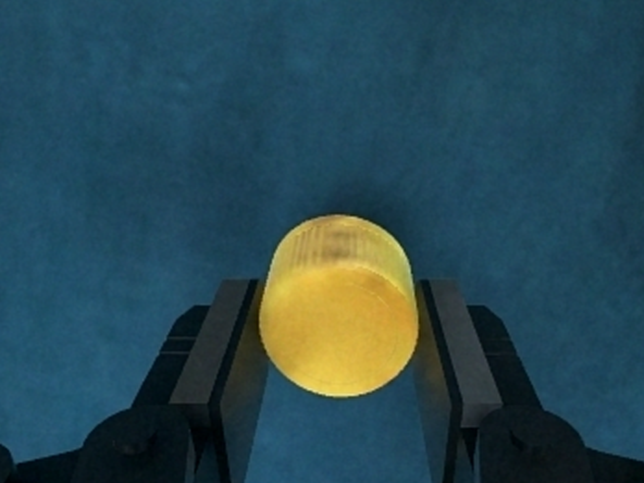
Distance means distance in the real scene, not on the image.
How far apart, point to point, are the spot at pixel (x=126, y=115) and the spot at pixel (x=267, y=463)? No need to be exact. Approximately 11 cm.
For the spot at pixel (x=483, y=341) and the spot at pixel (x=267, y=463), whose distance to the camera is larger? The spot at pixel (x=267, y=463) is further away.
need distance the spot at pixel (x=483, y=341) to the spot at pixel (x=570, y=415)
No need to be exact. I'd say 9 cm.
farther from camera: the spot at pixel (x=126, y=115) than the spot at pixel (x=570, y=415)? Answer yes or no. No.
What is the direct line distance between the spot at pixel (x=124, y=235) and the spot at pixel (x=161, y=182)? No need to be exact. 2 cm
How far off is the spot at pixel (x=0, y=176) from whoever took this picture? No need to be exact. It's about 14 cm away.
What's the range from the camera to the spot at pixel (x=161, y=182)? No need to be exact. It's roughly 14 cm from the lens.
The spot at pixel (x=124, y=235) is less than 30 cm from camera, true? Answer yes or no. Yes.
